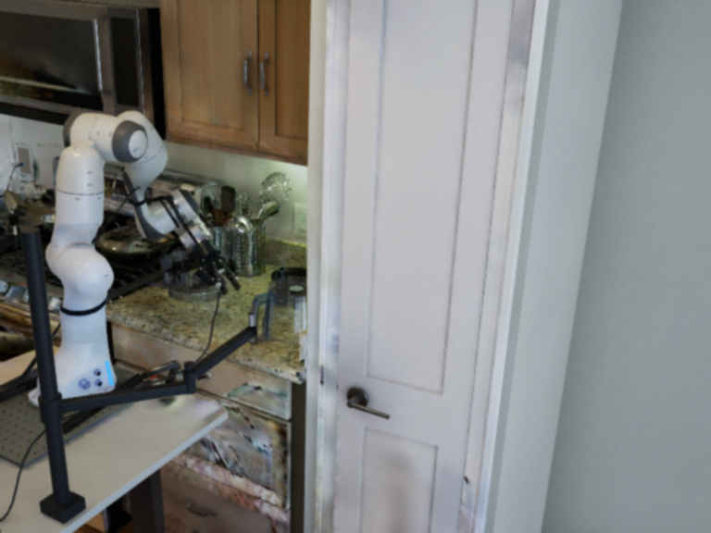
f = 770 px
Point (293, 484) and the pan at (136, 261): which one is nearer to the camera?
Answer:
Point (293, 484)
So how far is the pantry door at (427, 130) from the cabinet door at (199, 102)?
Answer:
0.98 m
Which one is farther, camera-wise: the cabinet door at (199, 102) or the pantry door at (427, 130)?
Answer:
The cabinet door
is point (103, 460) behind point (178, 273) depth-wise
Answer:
No
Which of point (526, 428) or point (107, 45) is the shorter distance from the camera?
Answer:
Point (526, 428)
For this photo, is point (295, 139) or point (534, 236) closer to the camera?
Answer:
Point (534, 236)
